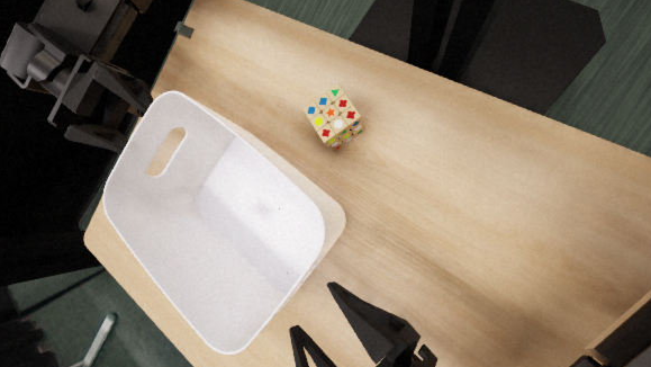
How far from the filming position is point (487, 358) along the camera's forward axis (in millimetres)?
291

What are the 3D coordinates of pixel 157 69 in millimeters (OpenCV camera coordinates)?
(-939, -635, 1308)

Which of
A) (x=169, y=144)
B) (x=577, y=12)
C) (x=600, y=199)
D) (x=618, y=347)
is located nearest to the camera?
(x=618, y=347)

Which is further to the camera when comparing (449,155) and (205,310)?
(449,155)

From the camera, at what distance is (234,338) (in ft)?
0.794

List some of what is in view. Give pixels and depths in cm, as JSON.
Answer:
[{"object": "wooden puzzle cube", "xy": [328, 108], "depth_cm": 31.1}, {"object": "white plastic bin", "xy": [223, 225], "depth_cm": 39.7}]

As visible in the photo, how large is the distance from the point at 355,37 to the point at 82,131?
2.600 ft

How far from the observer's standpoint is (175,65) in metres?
0.465

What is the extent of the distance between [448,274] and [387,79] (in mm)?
276

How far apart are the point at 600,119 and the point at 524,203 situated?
87.5 centimetres

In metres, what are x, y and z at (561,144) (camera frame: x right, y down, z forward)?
(0.272, -0.044, 0.292)

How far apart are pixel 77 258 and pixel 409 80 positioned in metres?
1.799

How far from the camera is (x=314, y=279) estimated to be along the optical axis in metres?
0.355

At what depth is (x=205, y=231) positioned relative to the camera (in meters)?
0.376

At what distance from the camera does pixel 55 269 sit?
1.106m

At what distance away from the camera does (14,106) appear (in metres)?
0.924

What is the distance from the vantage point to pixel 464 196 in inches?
12.33

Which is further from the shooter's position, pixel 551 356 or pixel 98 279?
pixel 98 279
